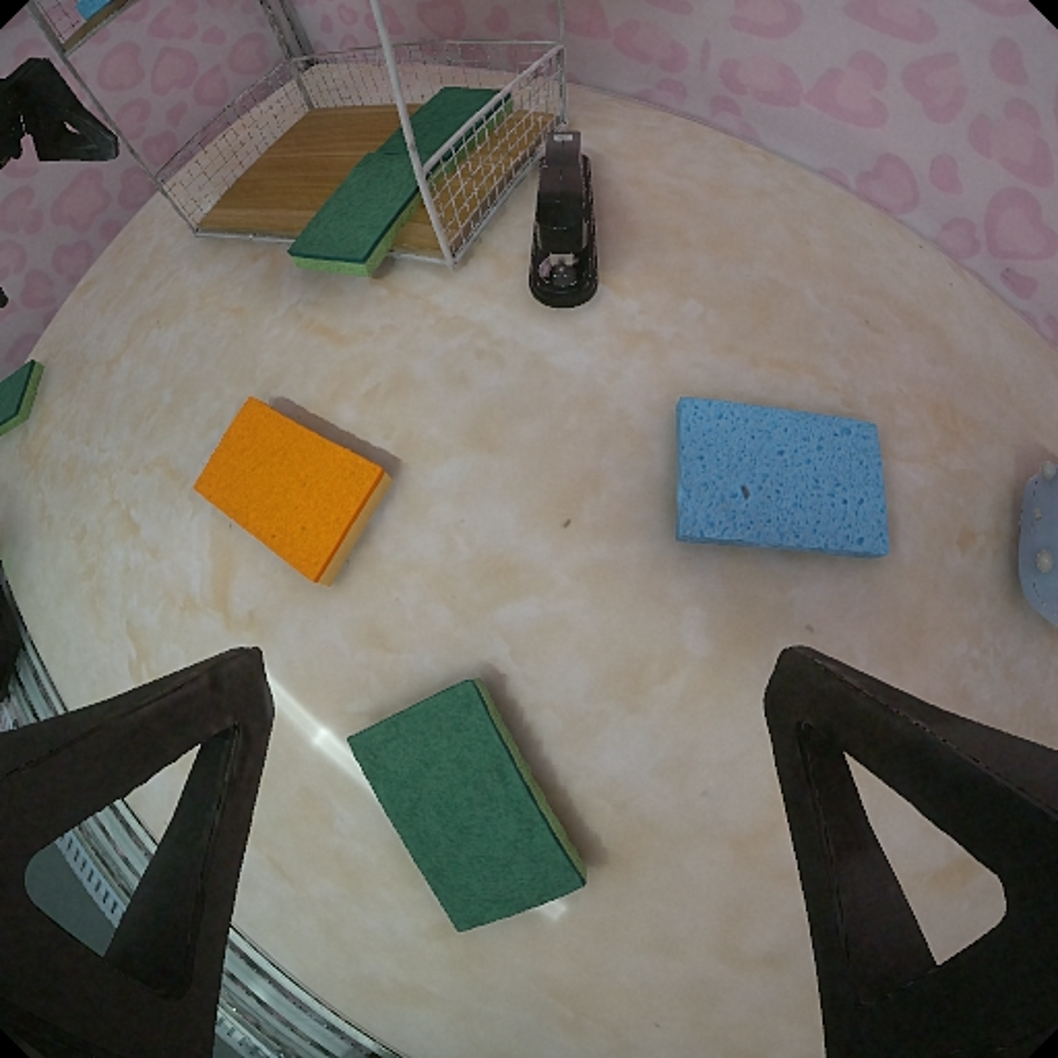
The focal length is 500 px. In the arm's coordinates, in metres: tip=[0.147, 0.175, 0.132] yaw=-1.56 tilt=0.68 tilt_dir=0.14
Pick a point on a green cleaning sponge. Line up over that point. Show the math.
Green cleaning sponge: pixel (451, 765)
Going straight down, the gripper lands at: (558, 664)
Gap right in the image ≈ -0.047 m
Gap up in the image ≈ -0.047 m
Image right, in the arm's axes = (cos(yaw), sin(yaw)) = (cos(-1.56), sin(-1.56)) = (0.011, -1.000)
Image up, in the arm's axes = (-sin(yaw), cos(yaw)) = (1.000, 0.011)
Move = gap right · image right + gap up · image up = -0.047 · (0.011, -1.000) + (-0.047) · (1.000, 0.011) = (-0.048, 0.046) m
Goal = tip + move = (0.147, 0.175) + (-0.048, 0.046) = (0.099, 0.221) m
Length of the move = √((-0.048)² + 0.046²) = 0.066 m
Already lined up (within 0.02 m)? 0.066 ≥ 0.02, so no
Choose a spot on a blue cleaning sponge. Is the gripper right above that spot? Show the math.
Blue cleaning sponge: pixel (800, 480)
Going straight down, the gripper lands at: (558, 664)
Gap right in the image ≈ 0.125 m
Gap up in the image ≈ 0.086 m
Image right, in the arm's axes = (cos(yaw), sin(yaw)) = (cos(-1.56), sin(-1.56)) = (0.011, -1.000)
Image up, in the arm's axes = (-sin(yaw), cos(yaw)) = (1.000, 0.011)
Move = gap right · image right + gap up · image up = 0.125 · (0.011, -1.000) + 0.086 · (1.000, 0.011) = (0.087, -0.124) m
Goal = tip + move = (0.147, 0.175) + (0.087, -0.124) = (0.234, 0.051) m
Length of the move = √(0.087² + (-0.124)²) = 0.151 m
Lined up (within 0.02 m)? 0.151 ≥ 0.02, so no
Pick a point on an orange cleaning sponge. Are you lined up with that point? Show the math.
Orange cleaning sponge: pixel (302, 521)
Going straight down, the gripper lands at: (558, 664)
Gap right in the image ≈ -0.130 m
Gap up in the image ≈ 0.069 m
Image right, in the arm's axes = (cos(yaw), sin(yaw)) = (cos(-1.56), sin(-1.56)) = (0.011, -1.000)
Image up, in the arm's axes = (-sin(yaw), cos(yaw)) = (1.000, 0.011)
Move = gap right · image right + gap up · image up = -0.130 · (0.011, -1.000) + 0.069 · (1.000, 0.011) = (0.068, 0.131) m
Goal = tip + move = (0.147, 0.175) + (0.068, 0.131) = (0.215, 0.306) m
Length of the move = √(0.068² + 0.131²) = 0.148 m
Lined up (within 0.02 m)? 0.148 ≥ 0.02, so no
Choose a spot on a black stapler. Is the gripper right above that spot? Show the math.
Black stapler: pixel (571, 199)
Going straight down, the gripper lands at: (558, 664)
Gap right in the image ≈ 0.014 m
Gap up in the image ≈ 0.230 m
Image right, in the arm's axes = (cos(yaw), sin(yaw)) = (cos(-1.56), sin(-1.56)) = (0.011, -1.000)
Image up, in the arm's axes = (-sin(yaw), cos(yaw)) = (1.000, 0.011)
Move = gap right · image right + gap up · image up = 0.014 · (0.011, -1.000) + 0.230 · (1.000, 0.011) = (0.230, -0.011) m
Goal = tip + move = (0.147, 0.175) + (0.230, -0.011) = (0.377, 0.164) m
Length of the move = √(0.230² + (-0.011)²) = 0.230 m
Lined up (within 0.02 m)? 0.230 ≥ 0.02, so no
